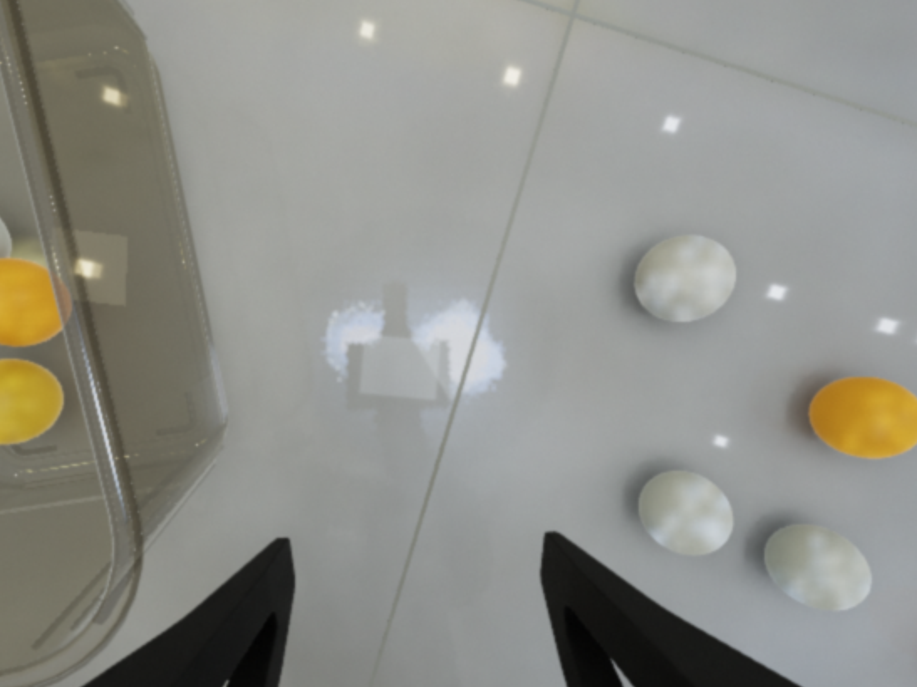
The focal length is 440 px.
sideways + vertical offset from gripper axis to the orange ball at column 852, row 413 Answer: right 211 mm; down 19 mm
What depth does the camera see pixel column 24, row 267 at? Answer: 197 mm
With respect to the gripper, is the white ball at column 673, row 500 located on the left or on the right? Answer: right
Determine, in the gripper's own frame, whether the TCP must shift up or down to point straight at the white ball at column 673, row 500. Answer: down
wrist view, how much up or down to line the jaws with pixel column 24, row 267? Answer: up 49 mm
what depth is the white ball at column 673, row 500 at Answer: 214 mm
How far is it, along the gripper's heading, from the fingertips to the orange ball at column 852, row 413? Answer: 108 mm
